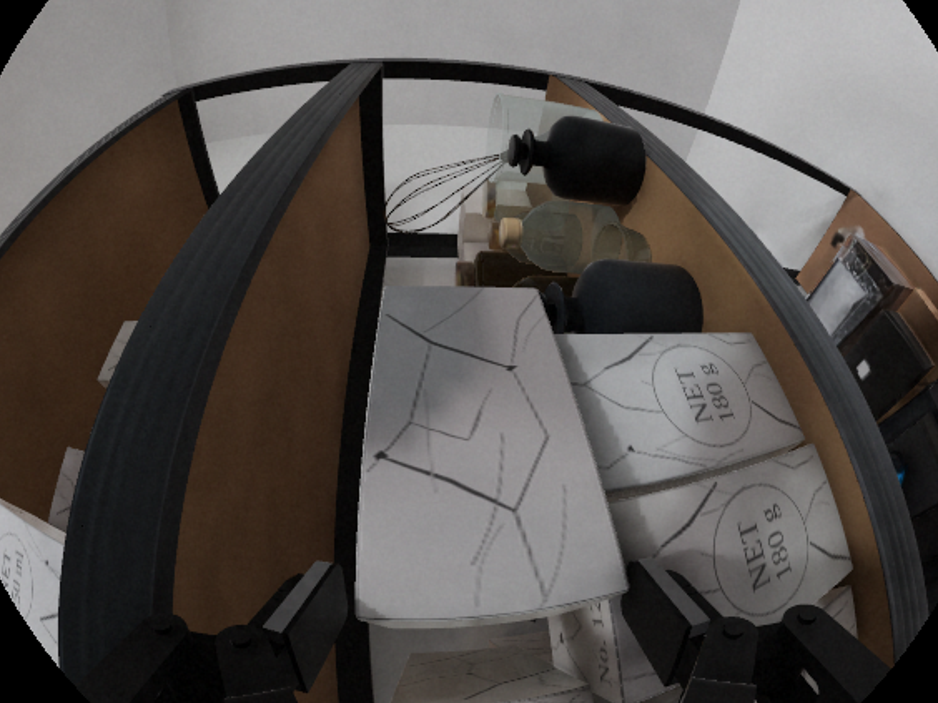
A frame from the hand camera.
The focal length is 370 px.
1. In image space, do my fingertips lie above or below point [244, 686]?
above
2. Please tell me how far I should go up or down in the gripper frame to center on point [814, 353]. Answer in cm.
up by 6.9 cm
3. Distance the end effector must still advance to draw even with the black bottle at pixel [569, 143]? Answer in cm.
~17.6 cm
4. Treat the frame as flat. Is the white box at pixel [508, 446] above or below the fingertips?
above
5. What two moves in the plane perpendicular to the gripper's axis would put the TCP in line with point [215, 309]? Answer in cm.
left by 11.0 cm / up by 8.9 cm
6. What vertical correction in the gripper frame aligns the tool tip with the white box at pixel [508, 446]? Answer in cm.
up by 4.2 cm
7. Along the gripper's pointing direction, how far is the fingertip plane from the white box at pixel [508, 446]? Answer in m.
~0.019 m
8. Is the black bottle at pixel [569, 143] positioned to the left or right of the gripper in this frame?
right
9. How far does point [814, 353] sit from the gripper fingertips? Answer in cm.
~21.1 cm
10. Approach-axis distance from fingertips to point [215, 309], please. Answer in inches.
~1.0 in
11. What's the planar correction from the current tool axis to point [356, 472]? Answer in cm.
left by 17.0 cm / down by 9.4 cm
